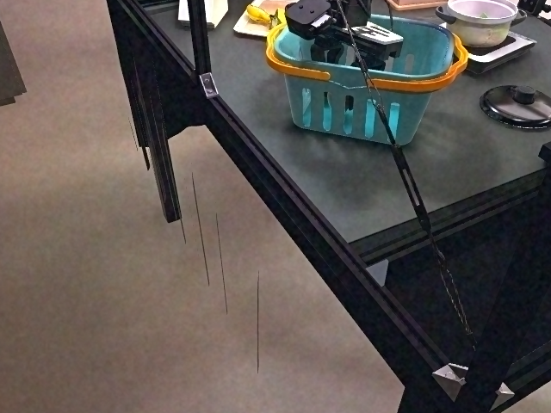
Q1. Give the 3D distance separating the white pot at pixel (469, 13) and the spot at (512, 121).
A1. Approx. 0.293 metres.

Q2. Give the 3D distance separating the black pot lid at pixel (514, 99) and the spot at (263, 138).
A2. Approx. 0.395 metres.

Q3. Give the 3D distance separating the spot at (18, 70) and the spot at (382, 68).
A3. Approx. 1.980 metres.

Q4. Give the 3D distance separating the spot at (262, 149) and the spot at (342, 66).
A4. Approx. 0.153 metres.

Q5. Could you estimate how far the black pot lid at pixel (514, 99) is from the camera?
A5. Approx. 0.779 metres.

